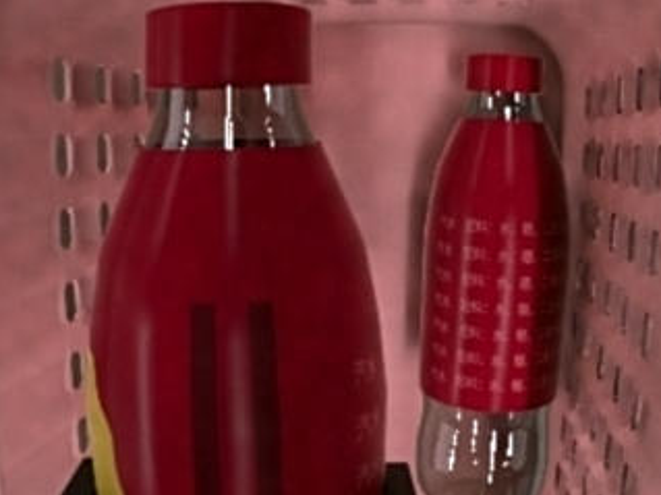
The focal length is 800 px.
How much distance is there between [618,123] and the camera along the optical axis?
0.781 ft

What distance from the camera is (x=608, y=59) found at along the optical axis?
0.246 metres

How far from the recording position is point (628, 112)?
0.231m

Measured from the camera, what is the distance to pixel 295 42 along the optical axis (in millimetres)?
130

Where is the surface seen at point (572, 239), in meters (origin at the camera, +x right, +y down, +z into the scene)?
(0.095, -0.004, 0.303)

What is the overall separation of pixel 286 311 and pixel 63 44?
143 millimetres

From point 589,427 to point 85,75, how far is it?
0.672ft

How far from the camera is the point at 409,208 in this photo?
13.35 inches

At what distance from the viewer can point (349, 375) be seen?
131mm

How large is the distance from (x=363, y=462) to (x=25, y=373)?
0.408ft

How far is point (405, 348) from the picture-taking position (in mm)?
351

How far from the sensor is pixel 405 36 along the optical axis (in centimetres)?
32.6

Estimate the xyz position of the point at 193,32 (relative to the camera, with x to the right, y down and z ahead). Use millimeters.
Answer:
(-22, -35, 124)

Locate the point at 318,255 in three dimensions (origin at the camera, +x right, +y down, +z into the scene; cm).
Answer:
(-0.2, 0.1, 12.7)

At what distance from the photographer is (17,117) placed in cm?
20.8
